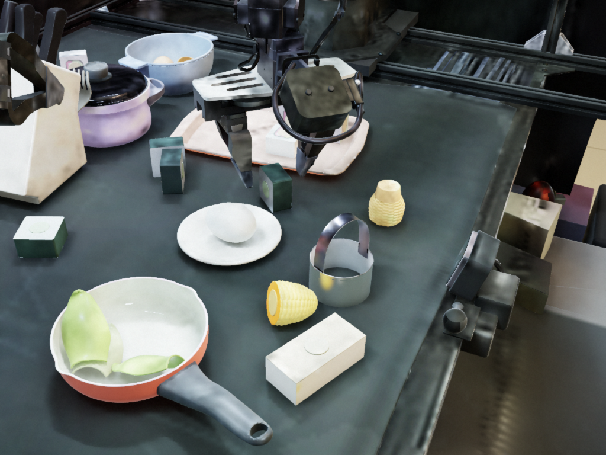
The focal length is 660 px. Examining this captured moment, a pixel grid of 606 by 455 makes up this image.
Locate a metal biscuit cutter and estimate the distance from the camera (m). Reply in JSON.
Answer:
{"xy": [339, 289], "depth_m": 0.552}

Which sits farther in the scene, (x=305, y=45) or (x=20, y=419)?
(x=305, y=45)

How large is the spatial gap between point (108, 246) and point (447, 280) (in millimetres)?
316

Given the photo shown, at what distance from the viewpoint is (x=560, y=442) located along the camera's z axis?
107.3cm

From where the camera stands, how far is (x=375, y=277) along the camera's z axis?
597mm

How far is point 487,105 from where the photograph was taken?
901mm

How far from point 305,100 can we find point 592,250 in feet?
2.389

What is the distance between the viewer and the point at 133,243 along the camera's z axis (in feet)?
2.070

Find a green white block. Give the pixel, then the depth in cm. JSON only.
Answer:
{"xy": [48, 239], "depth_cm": 59.8}

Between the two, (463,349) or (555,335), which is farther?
(555,335)

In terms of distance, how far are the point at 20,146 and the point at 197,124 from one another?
23.5 centimetres

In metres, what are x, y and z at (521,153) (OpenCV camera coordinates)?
(0.263, -0.090, 0.796)

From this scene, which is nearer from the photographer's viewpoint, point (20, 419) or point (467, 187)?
point (20, 419)

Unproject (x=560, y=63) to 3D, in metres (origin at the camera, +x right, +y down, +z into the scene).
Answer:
(0.398, -0.254, 1.019)

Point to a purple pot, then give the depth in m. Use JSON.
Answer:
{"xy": [125, 115], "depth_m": 0.763}

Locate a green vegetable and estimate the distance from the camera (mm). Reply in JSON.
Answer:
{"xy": [158, 365], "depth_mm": 461}

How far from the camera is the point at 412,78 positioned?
95.7 centimetres

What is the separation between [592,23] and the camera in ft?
3.339

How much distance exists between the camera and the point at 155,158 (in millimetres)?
716

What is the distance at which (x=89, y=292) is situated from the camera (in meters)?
0.522

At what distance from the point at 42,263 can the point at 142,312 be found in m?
0.128
